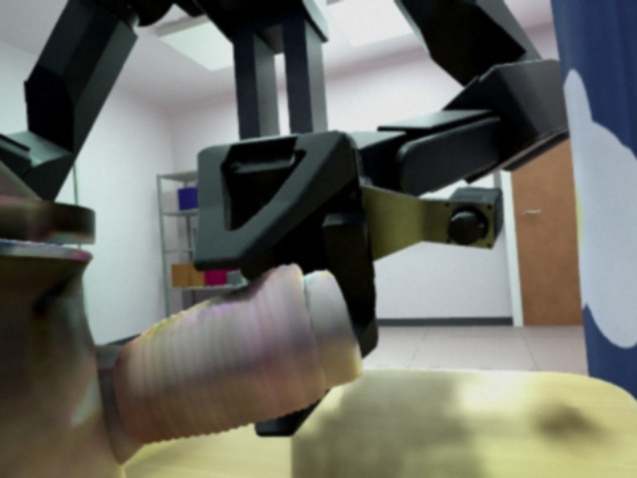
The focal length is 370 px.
### Range to point <214, 233>?
Approx. 12.3 cm

### Range to point <535, 133>?
Approx. 32.9 cm

### Range to point <563, 464>?
Approx. 15.6 cm

